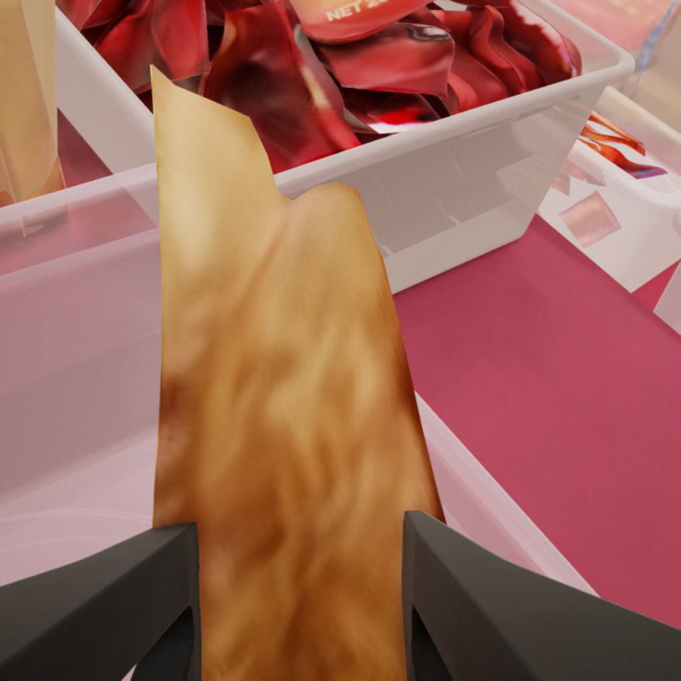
Estimate the distance between the camera and the spot at (462, 545).
Answer: 8.6 centimeters
Say the depth of the spot at (332, 670).
Answer: 12.3 centimeters
Which sits closer to the camera, the spot at (115, 657) or the spot at (373, 558), in this frame?
Answer: the spot at (115, 657)
Is the spot at (252, 356) nearer the camera than the spot at (195, 28) is? Reply YES or NO.
Answer: YES
Measure the straight-line distance from the spot at (320, 570) to the spot at (252, 356).
Answer: 4.0 centimeters
how far is it the spot at (332, 670) to the spot at (462, 545)
Answer: 4.9 centimeters
Can you estimate how far the spot at (195, 28) is from the spot at (115, 657)?
Answer: 32.6 centimeters
